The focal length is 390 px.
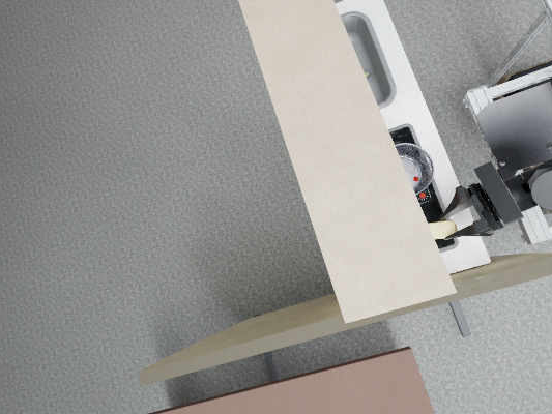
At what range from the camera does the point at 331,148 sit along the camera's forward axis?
42.8cm

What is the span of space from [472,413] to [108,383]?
4.663 feet

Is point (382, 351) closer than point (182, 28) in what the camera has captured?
Yes

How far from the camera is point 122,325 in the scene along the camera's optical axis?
1.645 m

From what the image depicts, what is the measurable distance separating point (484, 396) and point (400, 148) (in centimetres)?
104.0

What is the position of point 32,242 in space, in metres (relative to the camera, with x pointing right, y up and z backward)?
(-1.144, -0.168, -1.782)

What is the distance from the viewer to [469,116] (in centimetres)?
147.1

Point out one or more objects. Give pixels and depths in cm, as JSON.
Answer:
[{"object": "silver wire mesh container", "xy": [412, 167], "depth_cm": 82.3}]

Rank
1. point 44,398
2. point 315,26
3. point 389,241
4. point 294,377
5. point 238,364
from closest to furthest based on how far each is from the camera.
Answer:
point 389,241 → point 315,26 → point 294,377 → point 238,364 → point 44,398

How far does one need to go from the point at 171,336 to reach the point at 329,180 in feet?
4.573

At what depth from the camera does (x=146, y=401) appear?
5.199ft

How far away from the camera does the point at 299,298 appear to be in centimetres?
151.3

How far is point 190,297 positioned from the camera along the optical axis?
5.251ft

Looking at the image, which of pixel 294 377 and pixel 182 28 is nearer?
pixel 294 377

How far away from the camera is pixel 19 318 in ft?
5.738

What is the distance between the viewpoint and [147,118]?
1.739 meters

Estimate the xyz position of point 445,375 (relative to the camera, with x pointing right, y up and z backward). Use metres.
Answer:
(0.600, -0.595, -1.384)

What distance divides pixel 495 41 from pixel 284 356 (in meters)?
1.443
